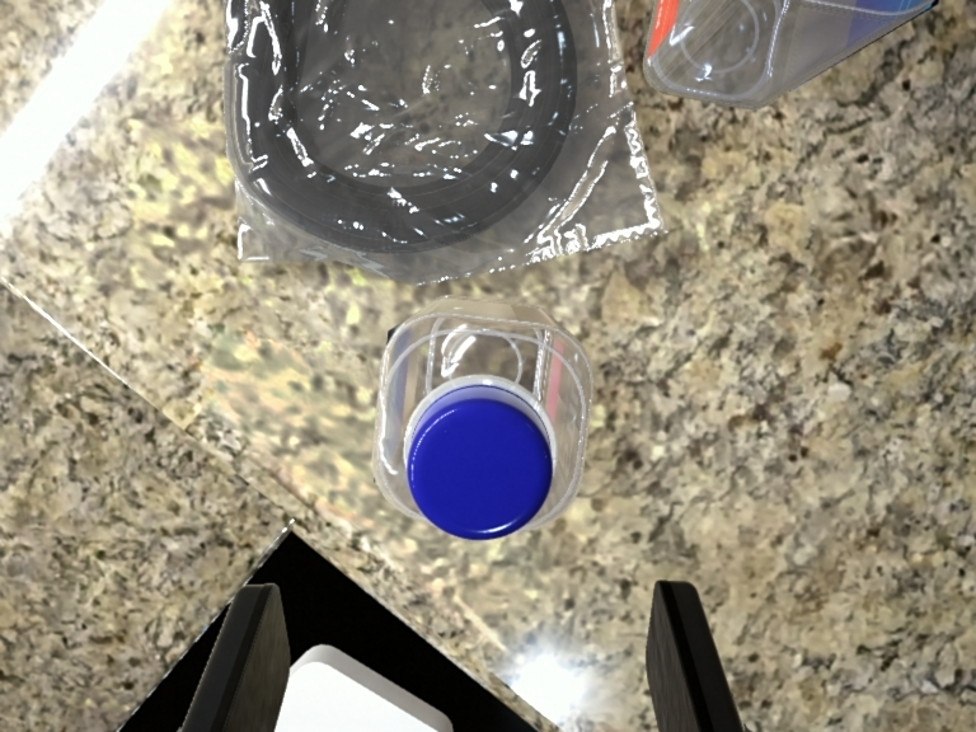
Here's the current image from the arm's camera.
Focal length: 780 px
TCP lateral offset to the spot at (28, 280) (cm; count right as positive): -19
the spot at (59, 261) lateral side vs the fingertips: left
lateral correction for the spot at (899, 256): right
jaw tips to the spot at (28, 280) forward along the gripper's axis (cm): 21
